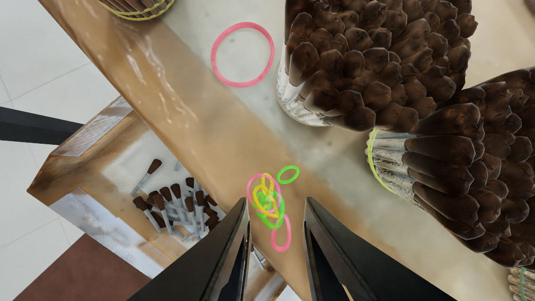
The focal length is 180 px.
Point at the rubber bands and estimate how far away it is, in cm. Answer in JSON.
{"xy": [269, 194], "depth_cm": 10.1}
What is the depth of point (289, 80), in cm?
7.7
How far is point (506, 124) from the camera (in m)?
0.054
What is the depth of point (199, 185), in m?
0.265
